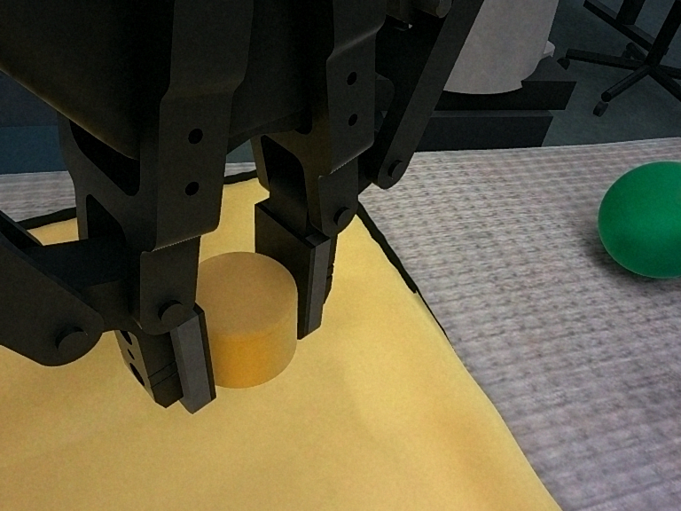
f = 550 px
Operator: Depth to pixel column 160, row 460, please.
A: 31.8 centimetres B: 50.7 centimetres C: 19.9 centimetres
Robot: C
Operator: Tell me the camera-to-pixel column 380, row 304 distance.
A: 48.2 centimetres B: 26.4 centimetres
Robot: B
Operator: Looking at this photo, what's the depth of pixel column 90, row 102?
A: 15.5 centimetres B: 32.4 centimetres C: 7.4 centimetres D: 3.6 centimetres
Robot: C
